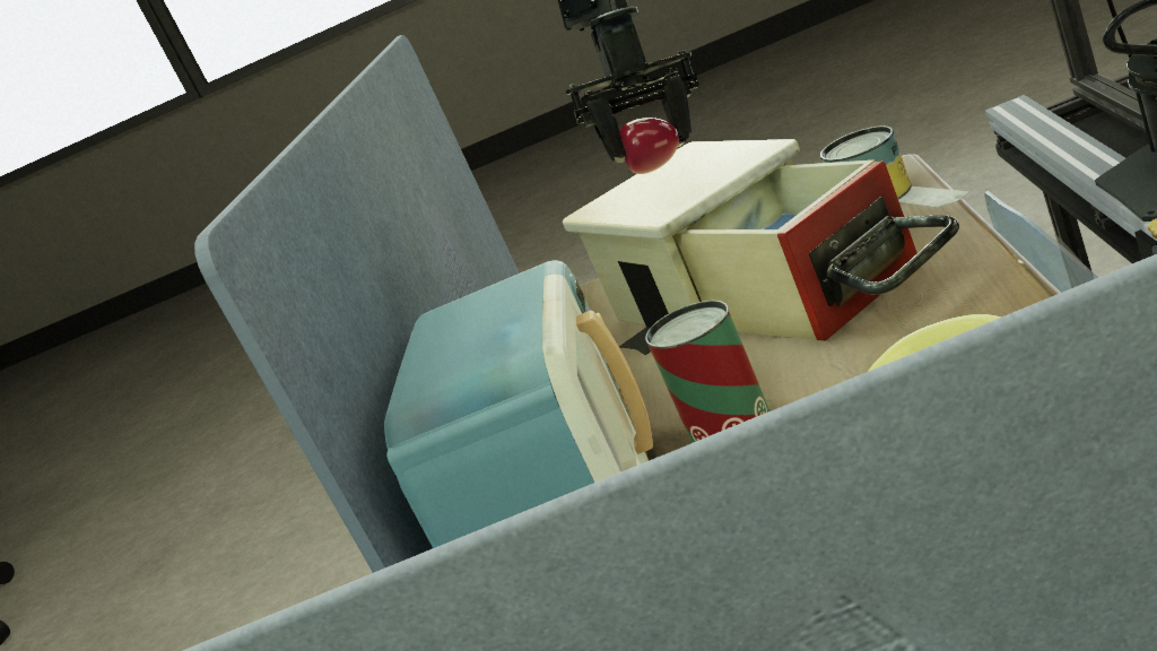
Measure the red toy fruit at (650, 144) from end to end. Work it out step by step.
Physical span ≈ 4.3 cm
Edge pixels: (624, 149), (678, 139)
Span in the image = √((678 − 624)² + (149 − 139)²) = 55 px
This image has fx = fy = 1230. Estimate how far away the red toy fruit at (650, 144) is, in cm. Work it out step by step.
Depth = focal length × physical span ÷ span in the image = 1230 × 4.3 ÷ 55 = 96.2 cm
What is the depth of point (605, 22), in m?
0.939
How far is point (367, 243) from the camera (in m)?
0.814
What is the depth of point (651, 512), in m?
0.498
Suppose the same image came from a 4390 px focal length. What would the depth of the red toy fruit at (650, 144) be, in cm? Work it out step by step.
Depth = focal length × physical span ÷ span in the image = 4390 × 4.3 ÷ 55 = 343.2 cm
